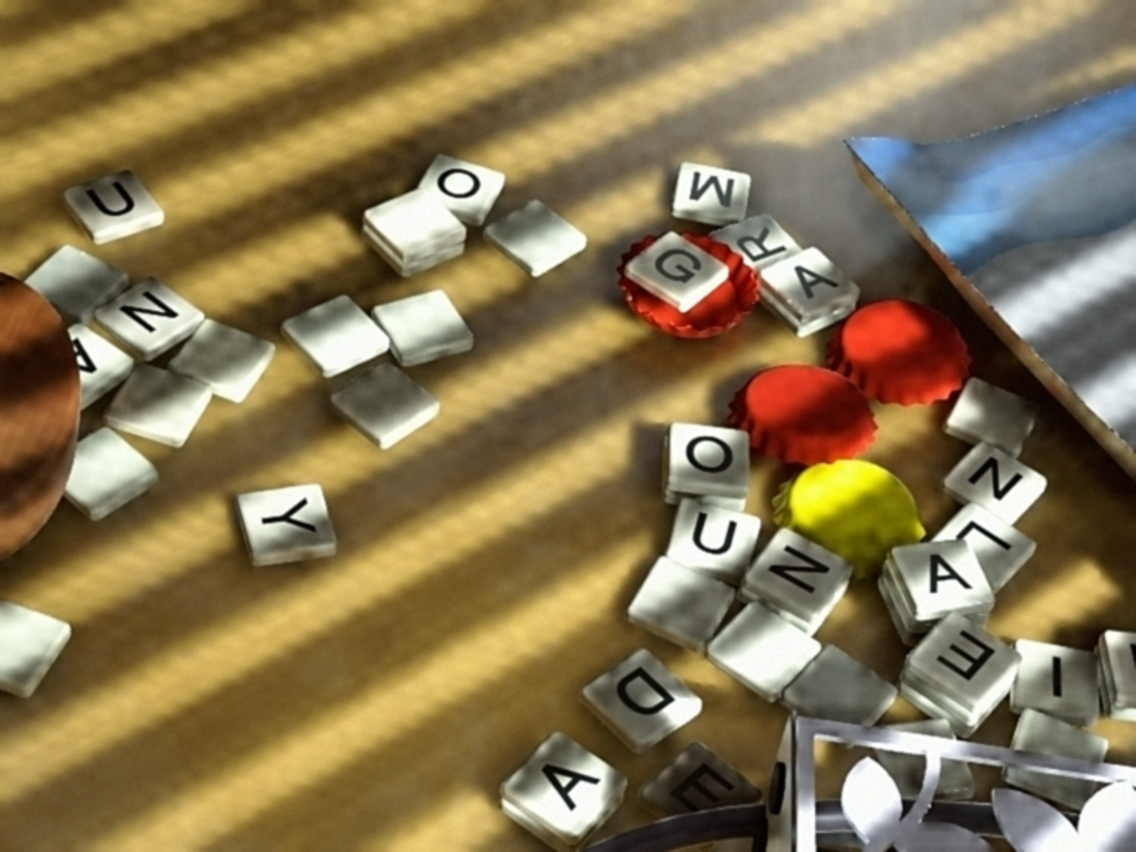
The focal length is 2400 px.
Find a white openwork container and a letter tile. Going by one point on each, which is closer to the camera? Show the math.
White openwork container: pixel (1101, 830), depth ~ 44.5 cm
Letter tile: pixel (639, 700), depth ~ 49.5 cm
Comparison: 44.5 < 49.5
Closer to the camera: white openwork container
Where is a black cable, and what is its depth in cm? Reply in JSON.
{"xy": [713, 826], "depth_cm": 46.5}
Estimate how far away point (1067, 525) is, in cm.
55.2
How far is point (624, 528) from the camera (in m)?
0.534
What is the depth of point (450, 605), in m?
0.512
